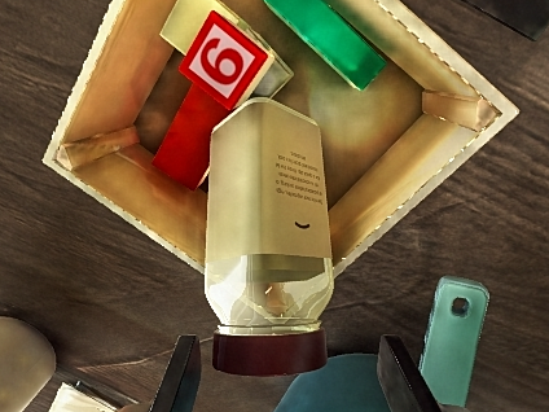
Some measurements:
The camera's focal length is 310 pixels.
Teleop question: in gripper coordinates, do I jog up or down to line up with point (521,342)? down
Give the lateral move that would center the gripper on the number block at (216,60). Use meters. 0.027 meters to the left
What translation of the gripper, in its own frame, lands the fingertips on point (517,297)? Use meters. 0.150 meters to the right, 0.024 meters down, 0.058 meters forward
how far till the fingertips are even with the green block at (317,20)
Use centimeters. 3.2 centimeters
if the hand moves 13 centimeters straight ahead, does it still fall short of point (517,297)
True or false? false
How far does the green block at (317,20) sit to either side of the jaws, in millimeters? 12 millimeters to the right
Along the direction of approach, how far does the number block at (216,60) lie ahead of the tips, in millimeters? 16 millimeters
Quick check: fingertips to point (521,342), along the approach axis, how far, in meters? 0.059 meters
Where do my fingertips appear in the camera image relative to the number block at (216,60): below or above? below
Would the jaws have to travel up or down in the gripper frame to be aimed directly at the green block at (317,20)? up
